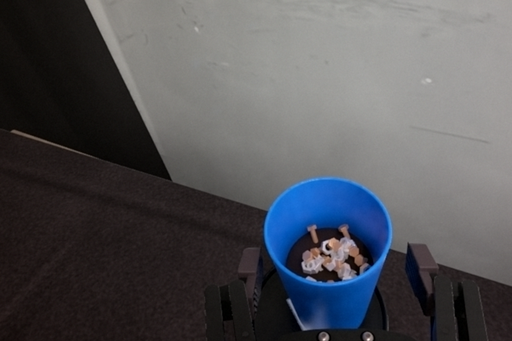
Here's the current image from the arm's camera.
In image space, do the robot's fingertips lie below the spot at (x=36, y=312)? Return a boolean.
False.
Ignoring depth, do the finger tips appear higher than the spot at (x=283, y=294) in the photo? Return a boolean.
True.
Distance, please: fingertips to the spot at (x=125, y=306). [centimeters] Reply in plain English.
About 25.1 cm from the spot at (x=125, y=306).
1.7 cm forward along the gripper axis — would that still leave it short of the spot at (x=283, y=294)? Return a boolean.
True
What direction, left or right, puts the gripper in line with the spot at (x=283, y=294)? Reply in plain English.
Going by the photo, left.
